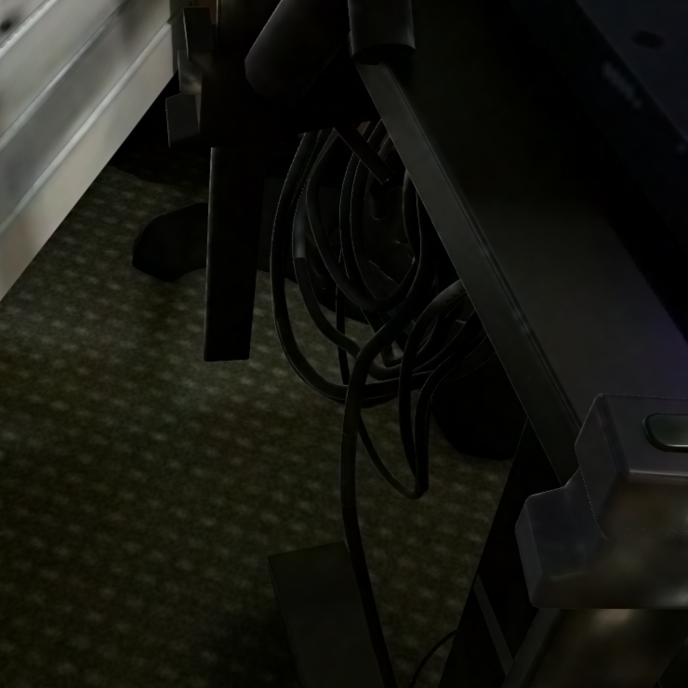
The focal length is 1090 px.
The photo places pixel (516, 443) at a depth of 111.1 cm.
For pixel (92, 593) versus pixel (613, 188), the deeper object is pixel (92, 593).
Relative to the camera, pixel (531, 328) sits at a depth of 19.6 cm.
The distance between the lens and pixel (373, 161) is 37.8 cm.
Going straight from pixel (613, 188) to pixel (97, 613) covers 83.0 cm.
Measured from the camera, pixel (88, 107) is 103.7 cm away.
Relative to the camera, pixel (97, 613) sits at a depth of 96.2 cm.
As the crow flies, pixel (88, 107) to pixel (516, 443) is 53.7 cm.
